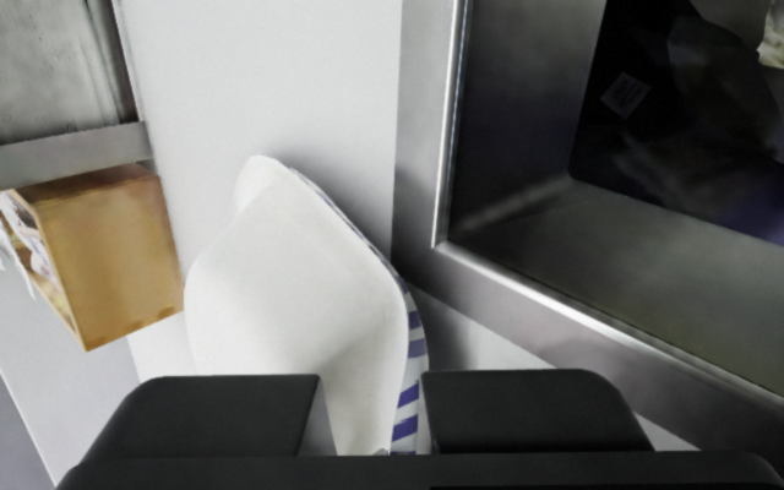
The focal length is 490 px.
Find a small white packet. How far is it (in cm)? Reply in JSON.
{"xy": [619, 91], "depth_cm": 37.6}
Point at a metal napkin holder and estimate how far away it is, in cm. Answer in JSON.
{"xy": [131, 135], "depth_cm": 25.7}
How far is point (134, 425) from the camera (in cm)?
4.5
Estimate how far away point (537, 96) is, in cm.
14.6
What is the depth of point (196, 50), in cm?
19.7
